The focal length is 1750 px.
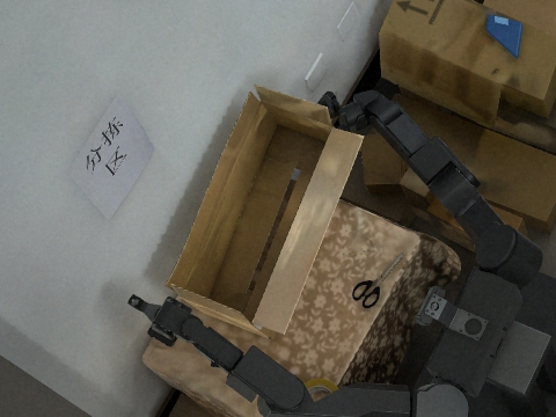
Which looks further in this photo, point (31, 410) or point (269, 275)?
point (31, 410)

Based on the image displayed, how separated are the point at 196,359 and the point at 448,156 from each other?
2.693ft

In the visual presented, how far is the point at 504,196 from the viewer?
15.656ft

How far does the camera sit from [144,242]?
4263 mm

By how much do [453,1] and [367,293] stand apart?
0.880 meters

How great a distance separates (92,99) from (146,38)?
0.198 meters

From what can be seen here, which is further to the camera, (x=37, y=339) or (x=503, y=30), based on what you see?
(x=503, y=30)

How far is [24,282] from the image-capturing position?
3841 mm

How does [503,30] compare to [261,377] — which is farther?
[503,30]

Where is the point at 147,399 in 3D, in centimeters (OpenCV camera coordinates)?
(-34.8, 50.9, 468.7)

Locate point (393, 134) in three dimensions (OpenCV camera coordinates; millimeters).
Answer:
(292, -186, 4435)

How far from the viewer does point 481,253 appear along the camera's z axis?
410.2 centimetres

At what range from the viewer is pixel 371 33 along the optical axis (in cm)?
493.2

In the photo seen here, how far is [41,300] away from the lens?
3.940 meters

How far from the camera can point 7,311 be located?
382.9 centimetres

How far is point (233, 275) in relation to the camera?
449.8 cm

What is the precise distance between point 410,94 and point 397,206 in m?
0.338
